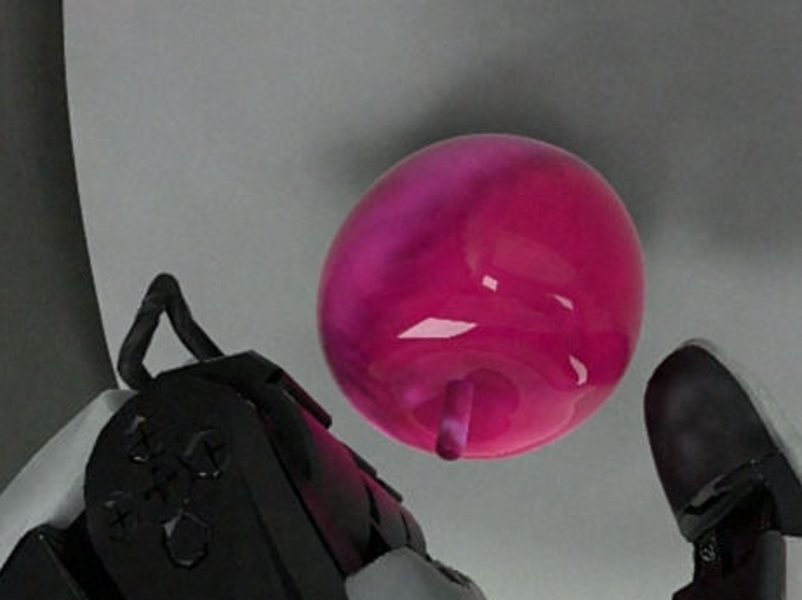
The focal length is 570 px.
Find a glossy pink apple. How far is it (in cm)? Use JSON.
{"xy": [430, 324], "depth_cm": 10.7}
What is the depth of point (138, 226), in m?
0.202
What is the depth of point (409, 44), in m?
0.139
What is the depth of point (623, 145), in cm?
14.6
